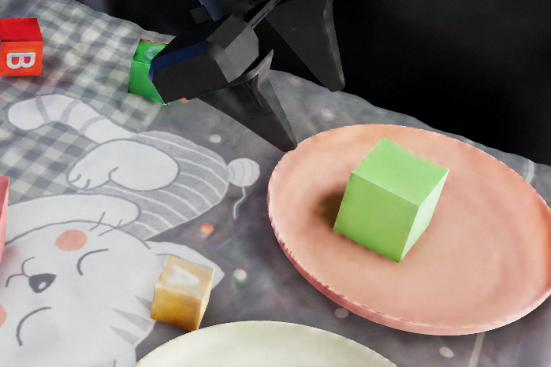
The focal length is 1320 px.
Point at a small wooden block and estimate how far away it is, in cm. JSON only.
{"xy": [179, 294], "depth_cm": 76.4}
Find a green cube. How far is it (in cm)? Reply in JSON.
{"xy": [382, 194], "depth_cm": 83.8}
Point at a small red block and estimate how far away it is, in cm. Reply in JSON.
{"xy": [13, 55], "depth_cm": 93.9}
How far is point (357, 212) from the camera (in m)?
0.855
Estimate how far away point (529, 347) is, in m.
0.815
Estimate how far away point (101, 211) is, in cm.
84.8
